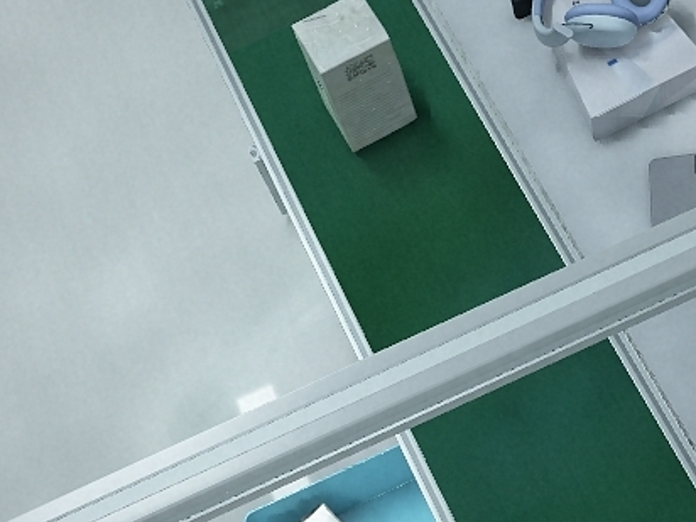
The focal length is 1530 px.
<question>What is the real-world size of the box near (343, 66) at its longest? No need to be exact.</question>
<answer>The estimate for the length of the box near (343, 66) is 19 centimetres.</answer>
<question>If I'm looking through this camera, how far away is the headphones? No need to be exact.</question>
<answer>The camera sees the headphones at a depth of 219 centimetres.</answer>
